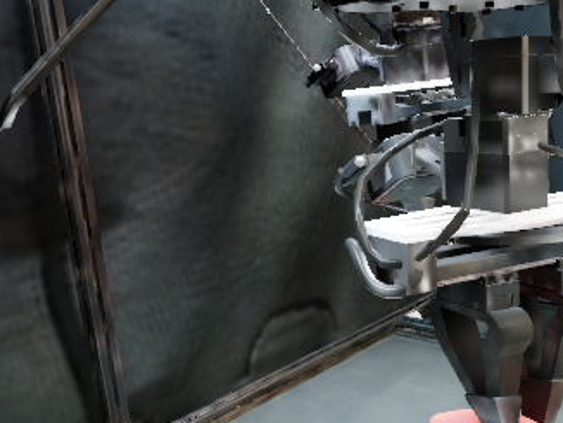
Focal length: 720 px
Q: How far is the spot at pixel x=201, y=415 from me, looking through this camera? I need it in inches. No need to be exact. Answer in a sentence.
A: The camera is 28 in from the spot at pixel x=201, y=415.
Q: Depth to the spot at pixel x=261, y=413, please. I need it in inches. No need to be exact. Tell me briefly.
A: About 29 in from the camera.
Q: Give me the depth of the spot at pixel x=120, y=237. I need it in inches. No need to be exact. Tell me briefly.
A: Roughly 28 in.
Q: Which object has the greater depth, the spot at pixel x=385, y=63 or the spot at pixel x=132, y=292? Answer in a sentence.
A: The spot at pixel x=132, y=292 is more distant.
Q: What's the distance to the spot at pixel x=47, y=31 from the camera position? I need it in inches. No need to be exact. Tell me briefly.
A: Depth: 23 in.
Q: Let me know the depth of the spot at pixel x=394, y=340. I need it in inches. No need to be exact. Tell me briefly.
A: About 36 in from the camera.
